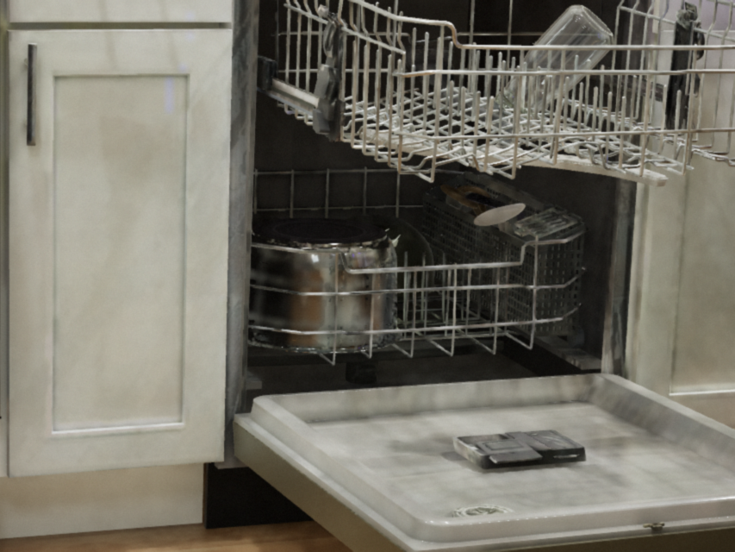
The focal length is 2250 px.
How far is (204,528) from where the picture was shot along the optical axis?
314.6 cm

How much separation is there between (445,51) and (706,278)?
0.515 m

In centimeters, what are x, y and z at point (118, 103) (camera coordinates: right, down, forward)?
(-32.1, -22.3, 290.7)

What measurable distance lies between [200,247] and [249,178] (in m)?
0.114

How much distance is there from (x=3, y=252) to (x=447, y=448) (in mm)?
633

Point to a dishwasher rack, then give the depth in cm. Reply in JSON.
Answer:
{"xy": [327, 83], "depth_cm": 276.8}

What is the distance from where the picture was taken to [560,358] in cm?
340.3

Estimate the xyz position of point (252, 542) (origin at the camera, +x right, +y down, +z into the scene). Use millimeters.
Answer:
(-157, 366, 3092)

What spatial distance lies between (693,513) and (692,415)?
425 millimetres

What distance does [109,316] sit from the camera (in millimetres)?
2964

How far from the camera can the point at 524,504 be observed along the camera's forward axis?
105.78 inches

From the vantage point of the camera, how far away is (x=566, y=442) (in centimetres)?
291.0

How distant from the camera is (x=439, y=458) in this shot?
2.908 metres

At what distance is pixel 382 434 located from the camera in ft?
9.935

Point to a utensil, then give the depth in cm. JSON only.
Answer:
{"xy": [492, 215], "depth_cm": 332.1}

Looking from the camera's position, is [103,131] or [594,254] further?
[594,254]

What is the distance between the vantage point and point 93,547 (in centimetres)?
305.0

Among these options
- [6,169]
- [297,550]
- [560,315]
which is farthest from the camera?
[560,315]

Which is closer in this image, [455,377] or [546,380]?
[546,380]
